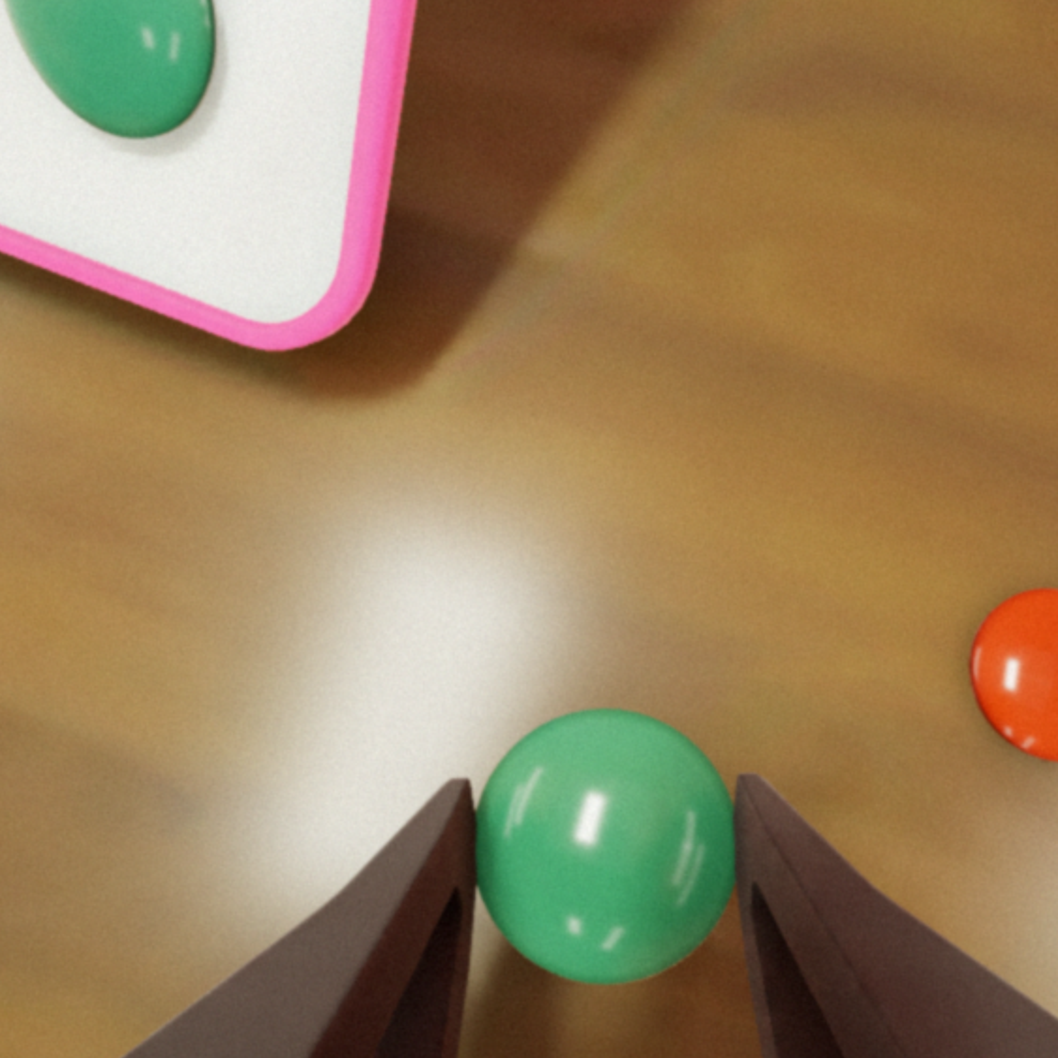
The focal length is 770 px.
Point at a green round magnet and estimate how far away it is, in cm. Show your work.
Location: (654, 850)
Endpoints: (606, 708), (606, 984)
Apparent span = 984 - 708 = 276 px
True span ≈ 3.9 cm
Distance = focal length * true span / apparent span = 770 * 3.9 / 276 = 10.9 cm
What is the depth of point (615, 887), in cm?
10.6
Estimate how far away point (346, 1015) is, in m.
0.06
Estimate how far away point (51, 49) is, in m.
0.13
